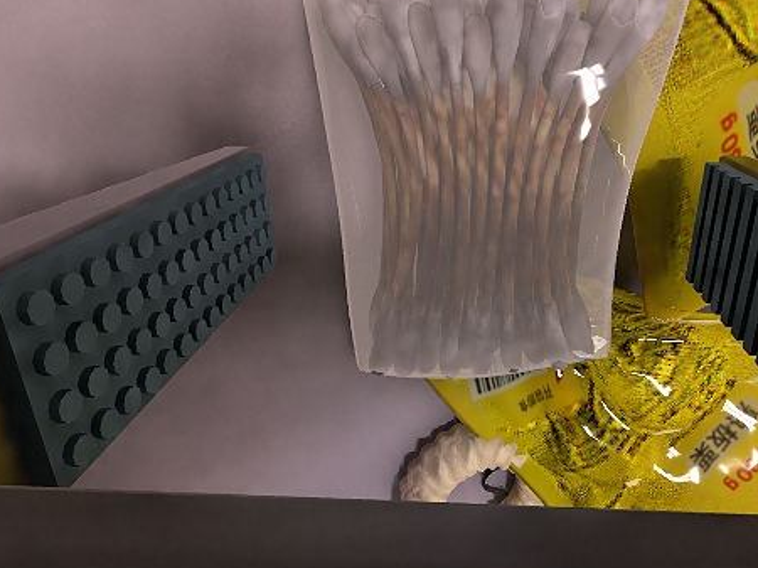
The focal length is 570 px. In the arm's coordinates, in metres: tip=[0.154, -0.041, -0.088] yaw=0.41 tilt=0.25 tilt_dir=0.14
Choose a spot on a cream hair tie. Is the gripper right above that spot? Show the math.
Cream hair tie: pixel (442, 467)
Spot straight below the gripper: (475, 193)
Error right in the image: about -0.007 m
Error up in the image: about -0.076 m
Image right, in the arm's axes = (cos(yaw), sin(yaw)) = (cos(0.41), sin(0.41)) = (0.917, 0.399)
Image up, in the arm's axes = (-sin(yaw), cos(yaw)) = (-0.399, 0.917)
Move = error right * image right + error up * image up = -0.007 * (0.917, 0.399) + (-0.076) * (-0.399, 0.917) = (0.024, -0.072) m
Goal = tip + move = (0.154, -0.041) + (0.024, -0.072) = (0.178, -0.113) m
Distance to move = sqrt(0.024^2 + (-0.072)^2) = 0.076 m
Lined up (within 0.02 m)? 0.076 >= 0.02, so no
